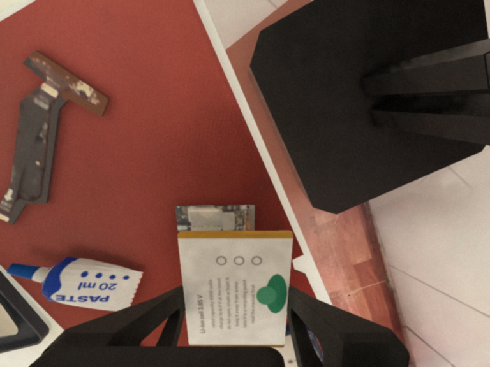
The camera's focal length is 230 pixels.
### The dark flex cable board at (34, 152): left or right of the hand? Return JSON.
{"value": "left"}

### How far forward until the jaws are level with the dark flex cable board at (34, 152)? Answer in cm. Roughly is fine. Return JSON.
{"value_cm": 1}

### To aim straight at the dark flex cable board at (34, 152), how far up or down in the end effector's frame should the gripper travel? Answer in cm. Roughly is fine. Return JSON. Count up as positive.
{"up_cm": 9}

